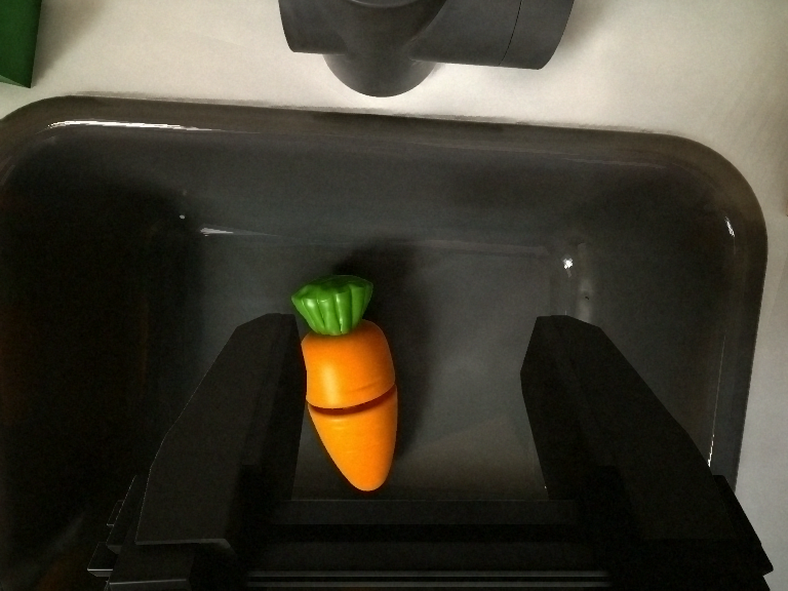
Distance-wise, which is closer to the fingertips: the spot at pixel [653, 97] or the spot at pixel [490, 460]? The spot at pixel [653, 97]
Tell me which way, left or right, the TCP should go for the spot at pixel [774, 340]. Right
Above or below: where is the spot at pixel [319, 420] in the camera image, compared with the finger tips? Below
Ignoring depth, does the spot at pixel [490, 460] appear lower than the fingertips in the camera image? Yes
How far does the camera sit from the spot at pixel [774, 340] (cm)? Approx. 14.0 centimetres
